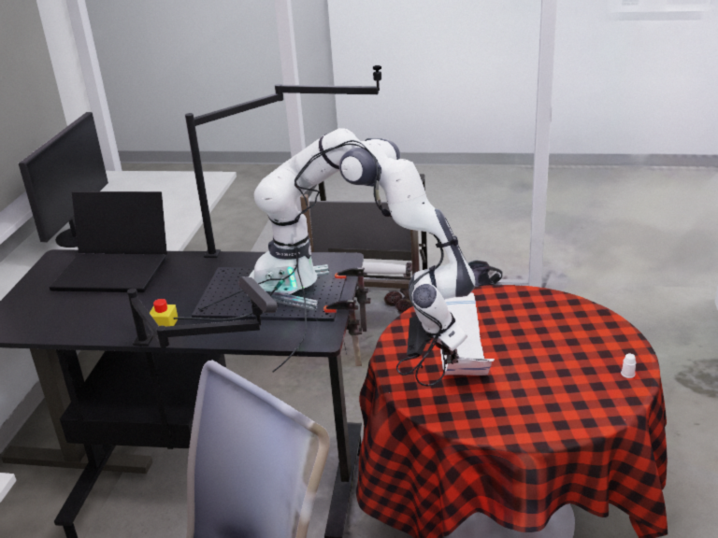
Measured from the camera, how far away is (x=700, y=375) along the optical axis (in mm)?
3764

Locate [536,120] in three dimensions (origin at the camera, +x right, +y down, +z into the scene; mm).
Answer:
(840, -702, 3953)

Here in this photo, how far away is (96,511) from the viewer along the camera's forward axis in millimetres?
3262

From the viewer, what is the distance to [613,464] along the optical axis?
2451 mm

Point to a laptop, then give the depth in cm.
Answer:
(108, 232), 301.9 cm

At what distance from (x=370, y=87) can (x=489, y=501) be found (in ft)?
4.627

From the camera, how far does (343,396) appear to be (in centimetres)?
295.8

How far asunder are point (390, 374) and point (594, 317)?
2.521 ft

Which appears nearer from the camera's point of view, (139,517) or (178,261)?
(178,261)

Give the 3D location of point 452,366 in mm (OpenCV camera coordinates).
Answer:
(285, 299, 2556)

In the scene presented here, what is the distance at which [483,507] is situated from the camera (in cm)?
250.7

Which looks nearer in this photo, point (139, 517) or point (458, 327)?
point (458, 327)

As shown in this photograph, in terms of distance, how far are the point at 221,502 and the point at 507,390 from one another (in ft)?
3.092

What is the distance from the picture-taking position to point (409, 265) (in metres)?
3.845

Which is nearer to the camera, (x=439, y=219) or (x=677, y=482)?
(x=439, y=219)

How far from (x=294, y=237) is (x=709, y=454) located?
1943 mm

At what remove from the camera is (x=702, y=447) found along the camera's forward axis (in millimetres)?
3358

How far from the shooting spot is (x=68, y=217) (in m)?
3.563
